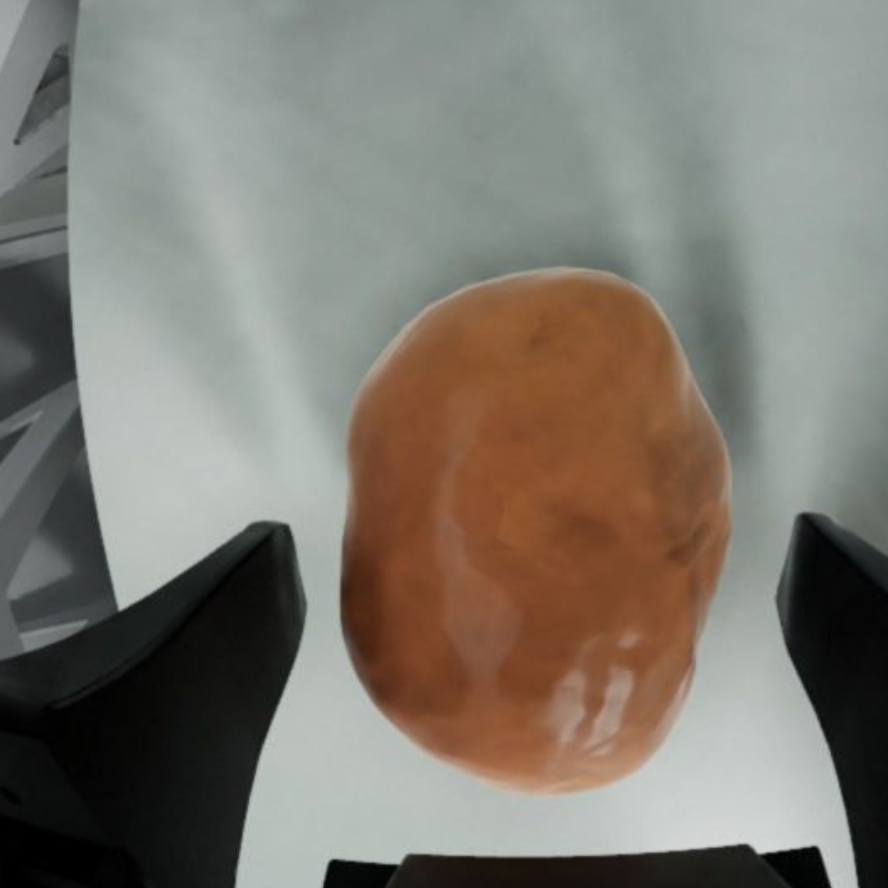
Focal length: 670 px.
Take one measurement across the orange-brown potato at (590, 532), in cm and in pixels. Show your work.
Real span: about 5.6 cm
Endpoints: (343, 523), (729, 538)
Span in pixels = sqrt((729 - 343)^2 + (538 - 523)^2) = 386 px
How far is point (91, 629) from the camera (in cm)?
7.6
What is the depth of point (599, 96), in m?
0.113
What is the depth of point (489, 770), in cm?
9.6
